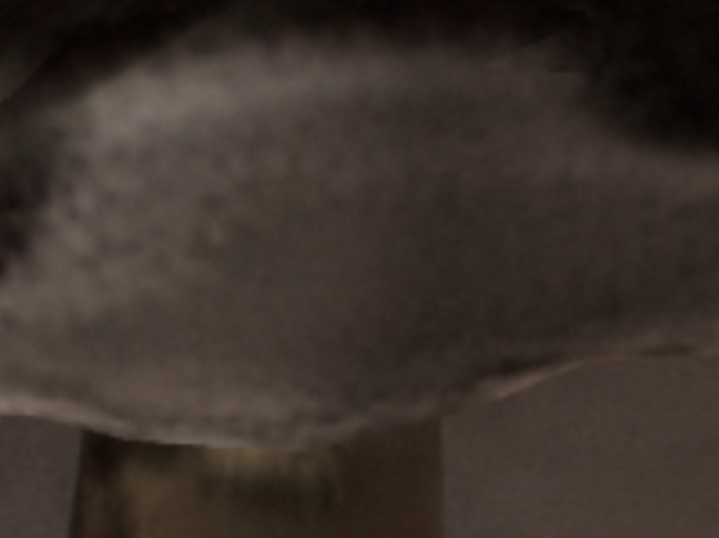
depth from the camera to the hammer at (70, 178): 0.082 m
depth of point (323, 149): 0.083 m
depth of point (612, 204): 0.087 m
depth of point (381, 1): 0.080 m
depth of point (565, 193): 0.086 m
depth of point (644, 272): 0.090 m
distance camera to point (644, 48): 0.084 m
